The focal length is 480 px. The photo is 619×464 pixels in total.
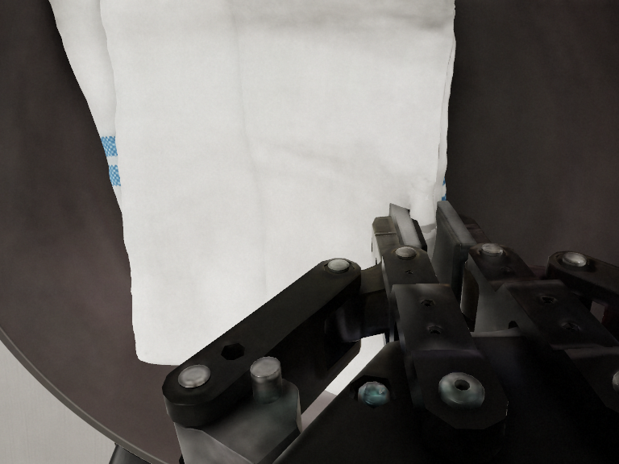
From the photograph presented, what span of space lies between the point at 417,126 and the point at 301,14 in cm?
5.6

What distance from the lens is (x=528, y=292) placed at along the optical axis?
0.326 feet

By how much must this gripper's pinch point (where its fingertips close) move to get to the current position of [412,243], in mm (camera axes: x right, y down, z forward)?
(-8, 5, -35)

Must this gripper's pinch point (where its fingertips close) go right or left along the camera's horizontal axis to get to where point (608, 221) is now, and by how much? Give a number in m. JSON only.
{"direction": "right", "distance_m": 0.084}

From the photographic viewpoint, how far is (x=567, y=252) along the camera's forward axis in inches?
4.85

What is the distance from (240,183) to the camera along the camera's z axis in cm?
21.1

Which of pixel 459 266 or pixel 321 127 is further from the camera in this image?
pixel 321 127

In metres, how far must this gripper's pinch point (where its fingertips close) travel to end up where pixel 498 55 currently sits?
0.078

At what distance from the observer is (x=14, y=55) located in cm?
21.1

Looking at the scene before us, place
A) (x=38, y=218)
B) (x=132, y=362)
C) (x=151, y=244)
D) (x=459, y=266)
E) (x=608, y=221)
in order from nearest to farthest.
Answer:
(x=459, y=266)
(x=608, y=221)
(x=151, y=244)
(x=38, y=218)
(x=132, y=362)

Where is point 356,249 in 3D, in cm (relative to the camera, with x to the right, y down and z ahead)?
(1.8, 0.7, 18.7)

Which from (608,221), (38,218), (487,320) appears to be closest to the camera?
(487,320)

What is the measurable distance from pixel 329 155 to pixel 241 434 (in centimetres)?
11.3

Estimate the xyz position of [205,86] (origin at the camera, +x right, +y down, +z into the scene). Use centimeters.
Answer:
(-4.2, -5.9, 19.6)

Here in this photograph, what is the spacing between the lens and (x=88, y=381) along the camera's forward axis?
25.4cm

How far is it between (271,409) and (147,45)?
16.3 cm

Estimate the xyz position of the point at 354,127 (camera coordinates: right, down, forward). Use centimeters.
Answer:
(1.6, -3.6, 16.6)

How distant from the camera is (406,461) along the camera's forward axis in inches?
2.78

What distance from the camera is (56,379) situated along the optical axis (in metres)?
0.244

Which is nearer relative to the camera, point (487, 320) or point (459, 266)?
point (487, 320)

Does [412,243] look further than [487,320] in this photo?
Yes

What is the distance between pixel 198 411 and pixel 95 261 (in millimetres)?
210

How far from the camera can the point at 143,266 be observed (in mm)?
230

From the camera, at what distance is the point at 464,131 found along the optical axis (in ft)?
0.657

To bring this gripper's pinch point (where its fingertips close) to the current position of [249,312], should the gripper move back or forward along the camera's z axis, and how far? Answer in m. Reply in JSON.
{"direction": "forward", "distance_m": 0.066}

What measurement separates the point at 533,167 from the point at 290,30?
11.4cm

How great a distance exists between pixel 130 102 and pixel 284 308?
0.143 m
